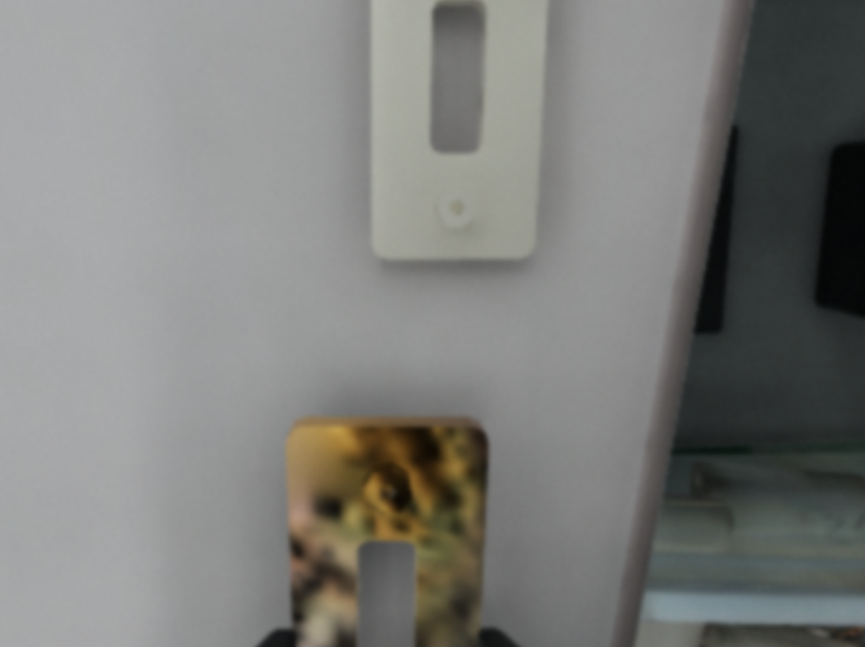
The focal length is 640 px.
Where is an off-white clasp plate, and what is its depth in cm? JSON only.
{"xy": [466, 200], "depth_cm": 8.5}
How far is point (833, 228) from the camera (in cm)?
60.9
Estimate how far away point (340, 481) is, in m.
0.072
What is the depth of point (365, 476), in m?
0.072
